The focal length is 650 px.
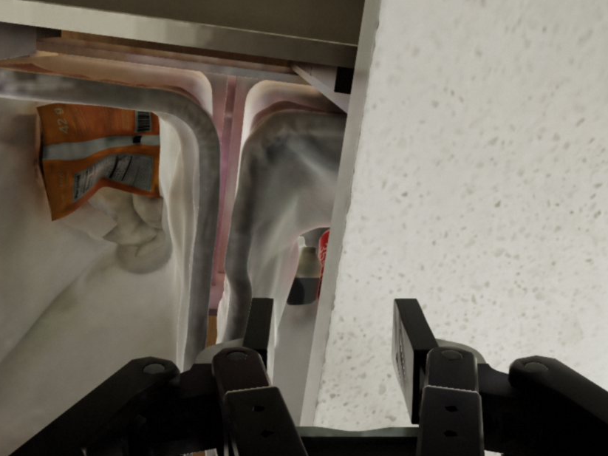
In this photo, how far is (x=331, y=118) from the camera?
0.51 metres

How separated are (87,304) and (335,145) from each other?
0.51 metres

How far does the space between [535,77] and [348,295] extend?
0.14 meters

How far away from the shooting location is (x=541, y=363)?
0.15m

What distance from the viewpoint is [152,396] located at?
14.3 centimetres

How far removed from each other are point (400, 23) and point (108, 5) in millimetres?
217

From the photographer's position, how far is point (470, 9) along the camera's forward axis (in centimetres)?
28.8

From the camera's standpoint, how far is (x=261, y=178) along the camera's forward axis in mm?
520

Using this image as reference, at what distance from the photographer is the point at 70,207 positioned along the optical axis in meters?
0.78

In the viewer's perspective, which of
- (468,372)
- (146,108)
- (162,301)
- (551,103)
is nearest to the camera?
(468,372)

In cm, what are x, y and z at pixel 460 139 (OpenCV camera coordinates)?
(7.3, -4.2, 30.5)

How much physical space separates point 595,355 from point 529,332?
4.2 cm

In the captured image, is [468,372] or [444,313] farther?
[444,313]

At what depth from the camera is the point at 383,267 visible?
32.1 cm

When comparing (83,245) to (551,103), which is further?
(83,245)

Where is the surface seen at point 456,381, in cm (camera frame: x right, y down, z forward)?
(3.4, 3.4, 14.5)

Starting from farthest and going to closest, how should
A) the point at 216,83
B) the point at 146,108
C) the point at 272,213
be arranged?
1. the point at 216,83
2. the point at 272,213
3. the point at 146,108

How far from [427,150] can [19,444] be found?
20.15 inches

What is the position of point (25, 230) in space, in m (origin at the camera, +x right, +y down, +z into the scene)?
(-0.319, 0.003, 0.744)

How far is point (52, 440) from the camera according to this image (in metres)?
0.12

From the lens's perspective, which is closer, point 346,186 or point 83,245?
point 346,186

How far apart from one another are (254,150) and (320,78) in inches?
3.91

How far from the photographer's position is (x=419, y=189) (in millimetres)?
311
